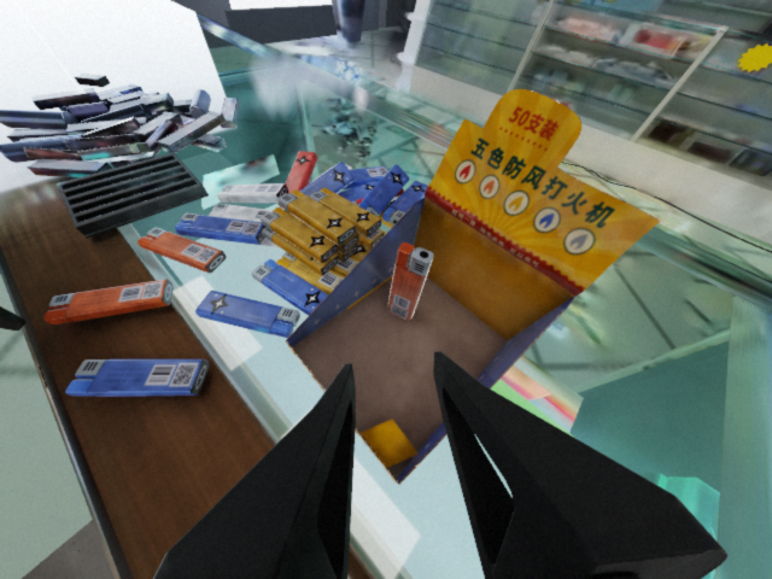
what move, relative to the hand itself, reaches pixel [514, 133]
84mm to the right, 98mm up and 99mm forward
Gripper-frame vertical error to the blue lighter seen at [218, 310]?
31mm down
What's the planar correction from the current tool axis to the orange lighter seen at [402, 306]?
18mm to the right and 32mm down
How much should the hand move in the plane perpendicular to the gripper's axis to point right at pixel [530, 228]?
97mm to the right and 42mm up
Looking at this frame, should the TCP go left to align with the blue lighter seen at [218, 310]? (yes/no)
yes
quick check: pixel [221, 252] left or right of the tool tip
left
